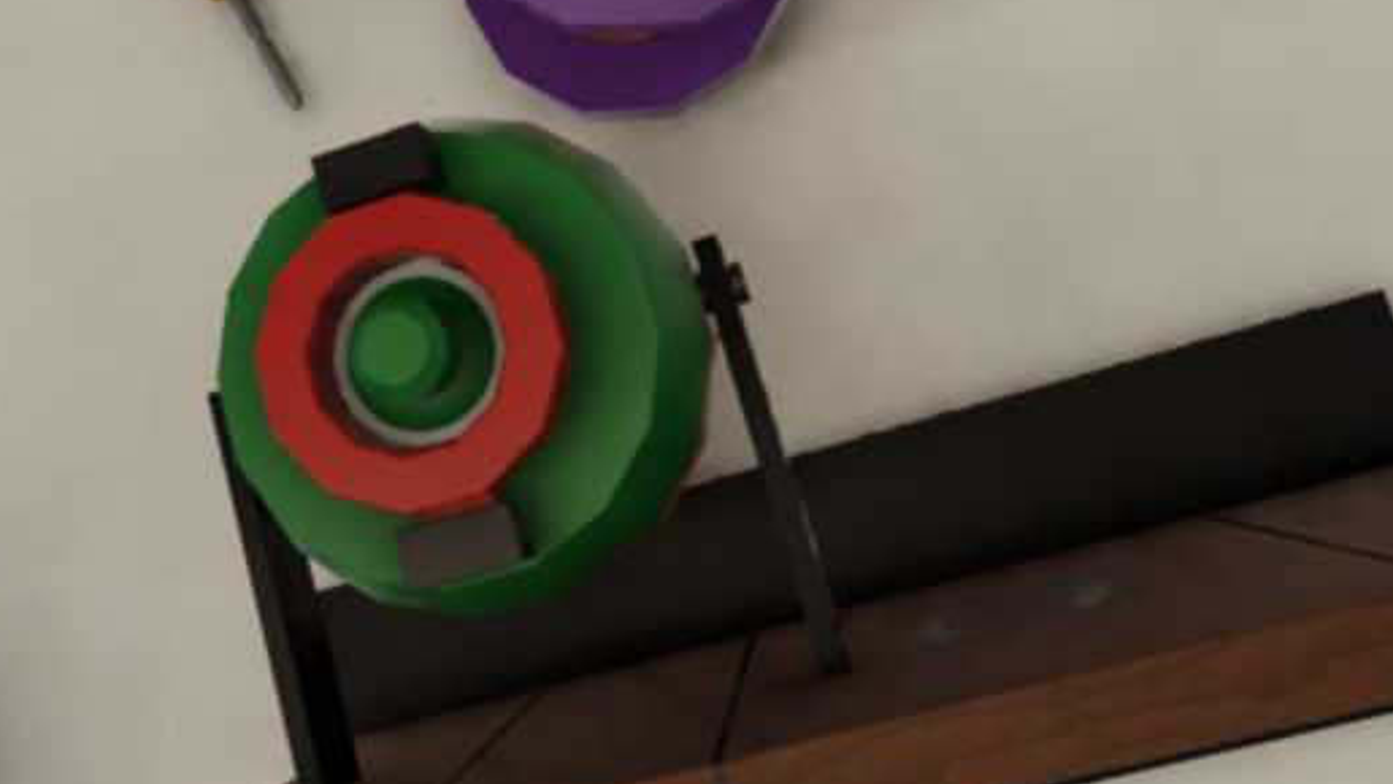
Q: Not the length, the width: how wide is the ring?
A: 6.4 cm
